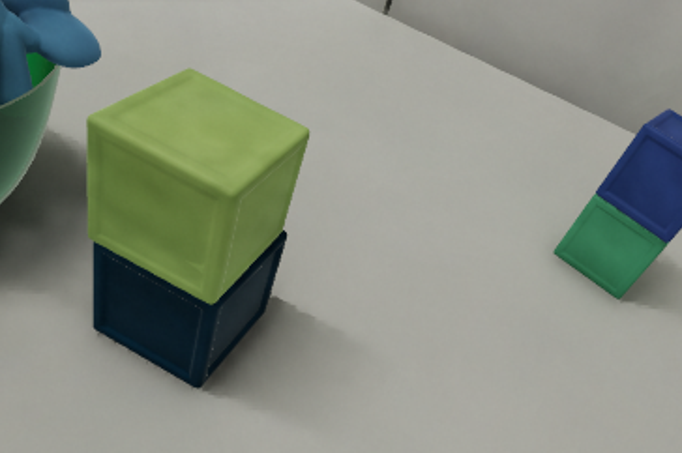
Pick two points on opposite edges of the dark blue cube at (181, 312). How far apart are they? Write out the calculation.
True size ≈ 7.3 cm
Endpoints: (94, 318), (265, 308)
Apparent size = √((265 - 94)² + (318 - 308)²) = 171 px
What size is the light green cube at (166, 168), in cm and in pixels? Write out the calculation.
True size ≈ 8.1 cm
Endpoints: (86, 127), (282, 228)
Apparent size = √((282 - 86)² + (228 - 127)²) = 220 px
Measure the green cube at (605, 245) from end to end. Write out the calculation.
True size ≈ 5.4 cm
Endpoints: (574, 223), (644, 273)
Apparent size = √((644 - 574)² + (273 - 223)²) = 86 px
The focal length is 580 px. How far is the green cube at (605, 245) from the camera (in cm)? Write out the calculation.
Distance from the camera = focal length × true size / apparent size = 580 × 5.4 / 86 = 36.4 cm
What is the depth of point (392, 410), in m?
0.267
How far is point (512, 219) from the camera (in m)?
0.422
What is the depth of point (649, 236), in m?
0.361
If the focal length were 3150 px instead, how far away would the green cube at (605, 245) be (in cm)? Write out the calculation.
Distance from the camera = focal length × true size / apparent size = 3150 × 5.4 / 86 = 197.8 cm
